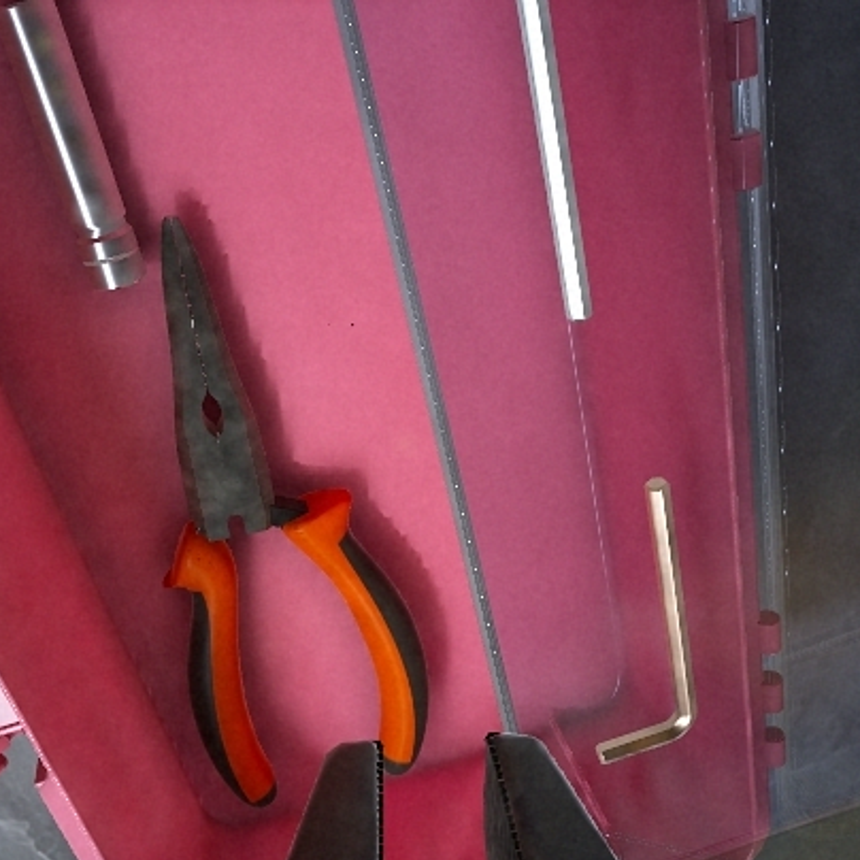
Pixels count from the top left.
The Euclidean distance from the gripper fingertips to the metal cylinder is 15.3 centimeters.
Measured against the claw, the point at (96,305) lies left.
The along-axis distance from the fingertips to the point at (96,305) works out to 14.7 centimeters.
